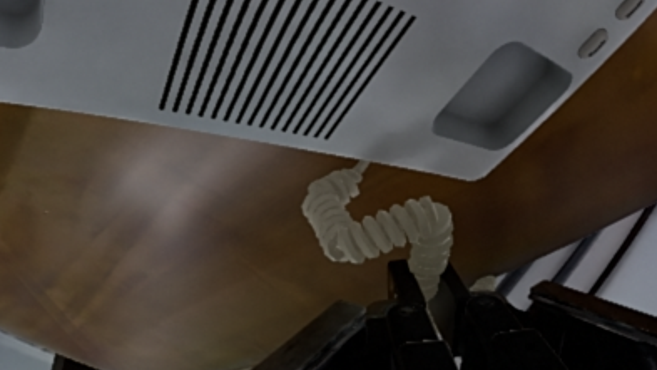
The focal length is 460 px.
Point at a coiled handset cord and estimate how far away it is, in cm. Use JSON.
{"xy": [422, 233], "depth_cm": 13.6}
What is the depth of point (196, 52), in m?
0.095
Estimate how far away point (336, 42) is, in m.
0.101
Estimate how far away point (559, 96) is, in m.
0.131
